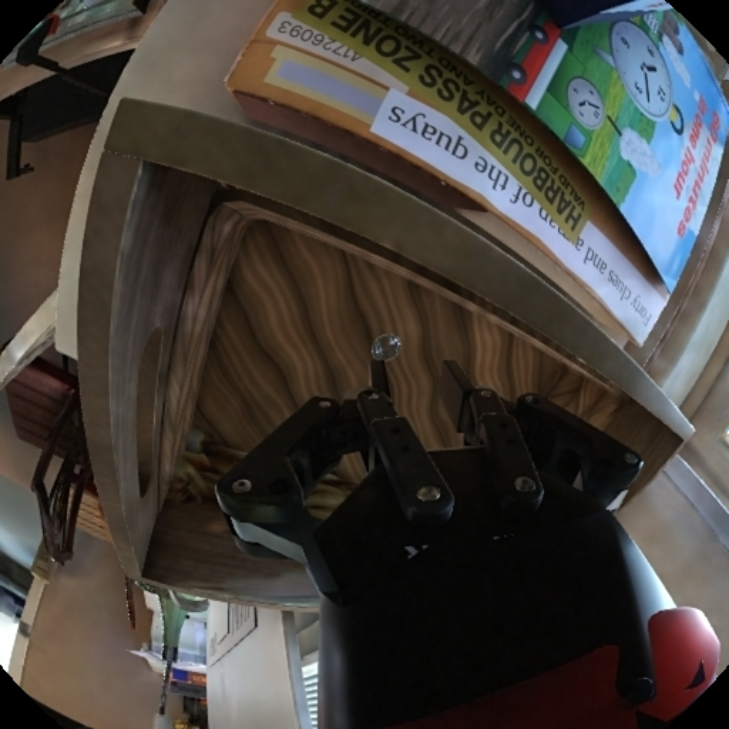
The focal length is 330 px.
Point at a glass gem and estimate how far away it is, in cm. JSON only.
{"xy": [380, 346], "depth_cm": 18.5}
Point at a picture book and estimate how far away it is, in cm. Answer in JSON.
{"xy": [625, 131], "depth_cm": 9.6}
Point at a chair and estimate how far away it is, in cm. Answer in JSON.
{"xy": [47, 387], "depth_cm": 77.6}
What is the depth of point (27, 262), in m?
0.888
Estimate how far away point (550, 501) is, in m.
0.072
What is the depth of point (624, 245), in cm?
14.4
